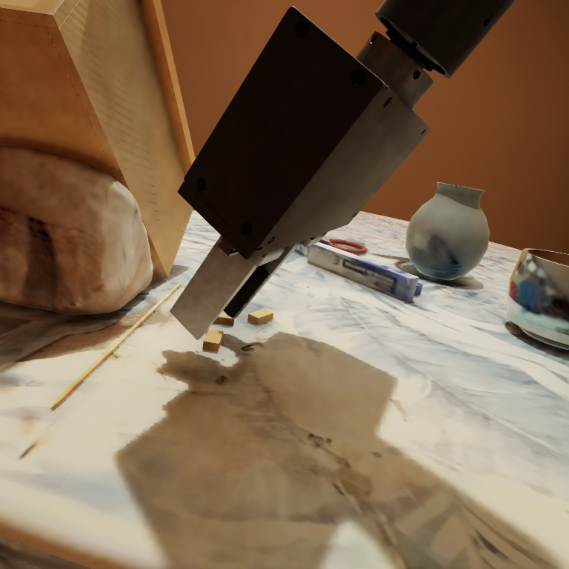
At what distance from the camera does the small tan wooden block at (x=216, y=339) appear? Give it in metres. 0.286 meters
depth of pixel (x=48, y=561)
Give it in metres. 0.145 meters
Given the wooden skewer at (x=92, y=367) and the grey vase at (x=461, y=221), return the one closer to the camera. the wooden skewer
